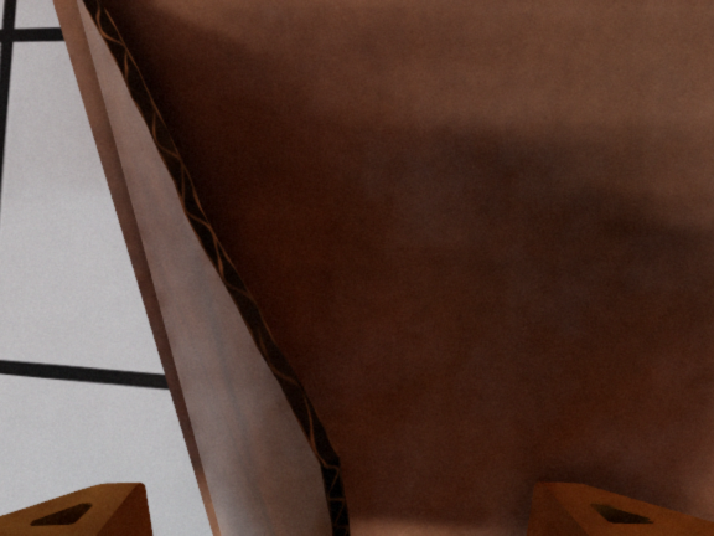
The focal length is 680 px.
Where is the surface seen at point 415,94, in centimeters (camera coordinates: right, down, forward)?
(0.6, -1.8, 6.9)

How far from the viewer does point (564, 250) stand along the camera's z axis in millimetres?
77

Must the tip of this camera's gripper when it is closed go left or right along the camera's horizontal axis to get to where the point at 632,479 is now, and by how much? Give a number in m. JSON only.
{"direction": "right", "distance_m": 0.041}

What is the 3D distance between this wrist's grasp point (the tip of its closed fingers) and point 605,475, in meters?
0.038

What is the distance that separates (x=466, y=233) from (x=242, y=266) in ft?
0.092

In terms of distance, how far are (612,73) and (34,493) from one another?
0.192m

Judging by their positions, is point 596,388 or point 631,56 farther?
point 596,388

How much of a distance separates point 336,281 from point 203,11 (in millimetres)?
35

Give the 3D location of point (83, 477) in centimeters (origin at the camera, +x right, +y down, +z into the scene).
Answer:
(-7.8, 6.0, 18.9)

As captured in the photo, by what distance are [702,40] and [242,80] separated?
0.145 ft

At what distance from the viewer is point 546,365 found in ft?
0.286

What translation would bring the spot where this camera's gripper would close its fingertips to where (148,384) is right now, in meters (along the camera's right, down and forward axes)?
(-0.056, -0.001, 0.093)

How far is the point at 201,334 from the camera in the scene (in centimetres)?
6.8

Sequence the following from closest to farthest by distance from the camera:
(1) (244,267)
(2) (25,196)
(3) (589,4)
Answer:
(3) (589,4) < (1) (244,267) < (2) (25,196)

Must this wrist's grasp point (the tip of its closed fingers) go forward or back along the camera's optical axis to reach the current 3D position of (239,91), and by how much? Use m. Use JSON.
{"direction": "back", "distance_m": 0.023}

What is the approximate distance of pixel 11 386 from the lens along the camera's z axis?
7.65 inches

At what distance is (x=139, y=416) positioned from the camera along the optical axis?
18.8 cm

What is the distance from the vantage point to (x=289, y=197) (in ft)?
0.257

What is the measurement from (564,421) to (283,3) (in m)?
0.064

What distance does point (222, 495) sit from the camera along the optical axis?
98 mm

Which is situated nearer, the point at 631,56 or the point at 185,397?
the point at 631,56

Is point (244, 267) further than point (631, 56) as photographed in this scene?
Yes

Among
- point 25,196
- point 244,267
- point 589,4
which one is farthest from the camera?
point 25,196

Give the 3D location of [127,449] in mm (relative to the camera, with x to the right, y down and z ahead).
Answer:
(-65, 51, 188)

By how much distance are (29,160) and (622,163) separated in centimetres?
17.9

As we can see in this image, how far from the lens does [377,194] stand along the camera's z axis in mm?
76

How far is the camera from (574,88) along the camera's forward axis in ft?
0.220
